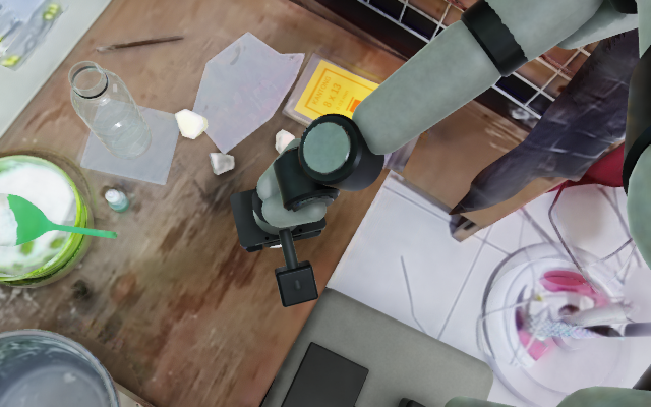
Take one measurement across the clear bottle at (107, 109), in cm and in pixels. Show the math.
Real span ≈ 6.5 cm
Opposite edges: (88, 126), (130, 91)
Apparent span = √((130 − 88)² + (126 − 91)²) = 55 px
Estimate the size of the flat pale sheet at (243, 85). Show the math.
Real span ≈ 15.4 cm
Opposite edges: (204, 117), (285, 53)
Apparent span = √((285 − 204)² + (117 − 53)²) = 103 px
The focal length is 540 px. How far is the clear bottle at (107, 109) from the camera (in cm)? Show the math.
Distance = focal length × real span / apparent span = 540 × 6.5 / 55 = 63.8 cm
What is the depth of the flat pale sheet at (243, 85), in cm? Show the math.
Distance = focal length × real span / apparent span = 540 × 15.4 / 103 = 80.7 cm
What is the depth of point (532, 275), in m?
1.499
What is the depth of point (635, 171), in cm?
20.8
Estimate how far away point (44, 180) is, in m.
0.705
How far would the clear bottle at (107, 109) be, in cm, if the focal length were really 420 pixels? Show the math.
Distance = focal length × real span / apparent span = 420 × 6.5 / 55 = 49.6 cm
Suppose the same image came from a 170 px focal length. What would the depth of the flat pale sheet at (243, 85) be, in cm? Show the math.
Distance = focal length × real span / apparent span = 170 × 15.4 / 103 = 25.4 cm
